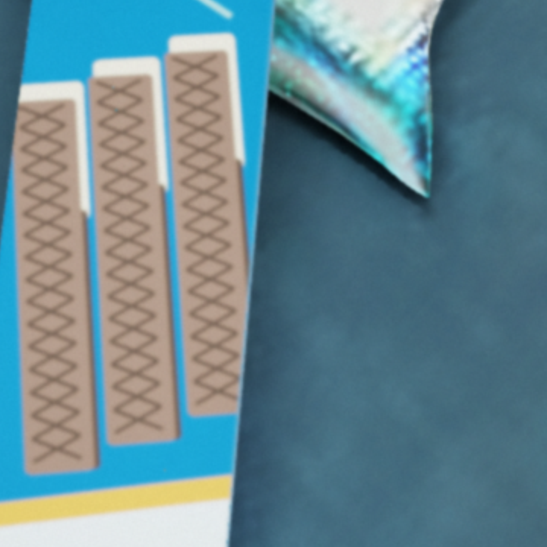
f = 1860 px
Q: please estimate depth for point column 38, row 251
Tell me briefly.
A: About 35.9 cm from the camera.
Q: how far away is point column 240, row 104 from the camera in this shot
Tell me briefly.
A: Maybe 37.1 cm.
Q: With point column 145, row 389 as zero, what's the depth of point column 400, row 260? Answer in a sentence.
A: The gap is 7.6 cm.
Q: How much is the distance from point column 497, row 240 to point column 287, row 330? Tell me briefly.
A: About 5.5 cm, straight-line.
